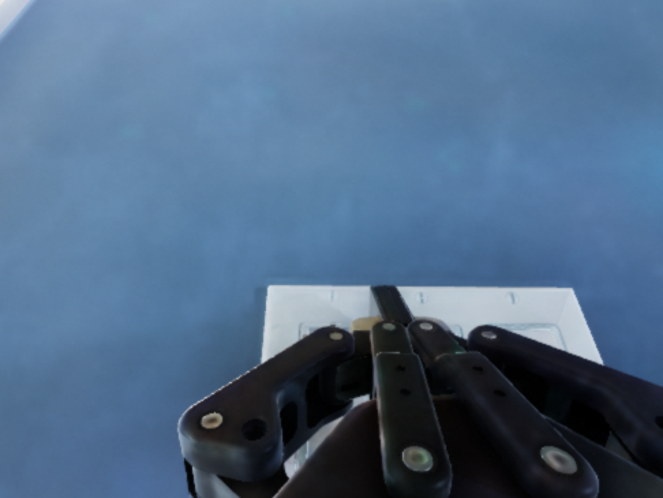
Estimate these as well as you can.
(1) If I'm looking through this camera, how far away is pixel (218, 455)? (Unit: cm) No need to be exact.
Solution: Approximately 7 centimeters.
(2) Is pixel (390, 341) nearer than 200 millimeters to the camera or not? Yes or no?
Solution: Yes
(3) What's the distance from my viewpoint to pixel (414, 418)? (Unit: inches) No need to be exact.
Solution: 3 inches.
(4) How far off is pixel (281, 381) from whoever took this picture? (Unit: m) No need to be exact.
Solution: The depth is 0.09 meters.
